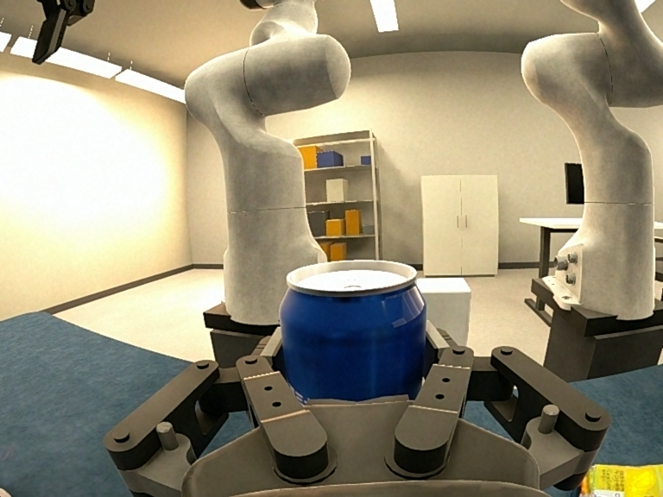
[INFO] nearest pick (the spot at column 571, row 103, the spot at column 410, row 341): the spot at column 410, row 341
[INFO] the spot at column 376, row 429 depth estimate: 2.7 inches
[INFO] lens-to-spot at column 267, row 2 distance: 18.5 inches
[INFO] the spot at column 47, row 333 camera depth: 12.6 inches
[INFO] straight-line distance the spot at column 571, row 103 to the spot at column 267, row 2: 22.9 inches
